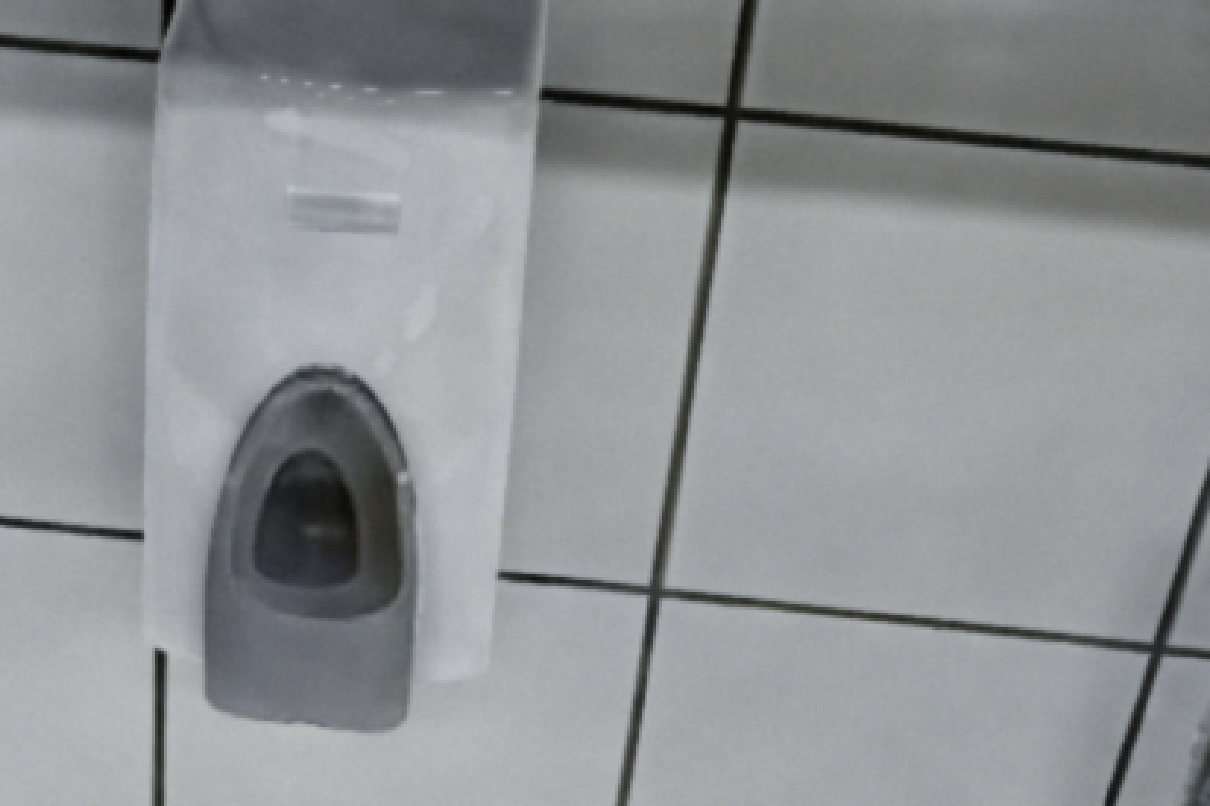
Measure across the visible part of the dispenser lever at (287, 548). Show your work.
Real size: about 7.5 cm
Endpoints: (208, 548), (421, 548)
Size in the image = 421 - 208 = 213 px
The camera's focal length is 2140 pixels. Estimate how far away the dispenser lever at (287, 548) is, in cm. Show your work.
Distance = focal length * real size / size in the image = 2140 * 7.5 / 213 = 75.4 cm
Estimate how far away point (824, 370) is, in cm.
80.9
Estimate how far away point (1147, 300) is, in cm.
78.2
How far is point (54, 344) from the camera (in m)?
0.834
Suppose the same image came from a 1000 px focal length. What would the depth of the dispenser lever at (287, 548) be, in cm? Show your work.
Distance = focal length * real size / size in the image = 1000 * 7.5 / 213 = 35.2 cm
